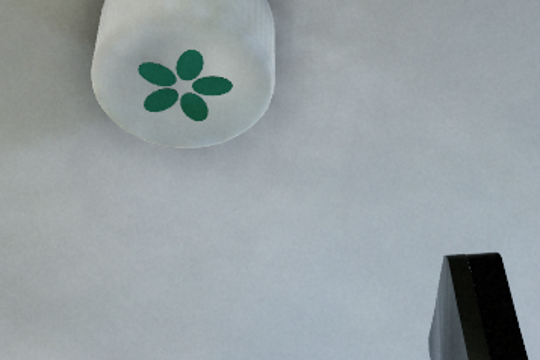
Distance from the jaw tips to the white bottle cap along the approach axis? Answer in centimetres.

Around 3.1 cm forward.

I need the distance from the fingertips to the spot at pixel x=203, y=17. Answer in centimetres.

3.6 cm from the fingertips.

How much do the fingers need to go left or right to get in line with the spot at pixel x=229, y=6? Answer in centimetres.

My estimate is 0.5 cm right.

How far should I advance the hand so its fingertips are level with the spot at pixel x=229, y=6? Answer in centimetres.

The spot at pixel x=229, y=6: 3.5 cm.

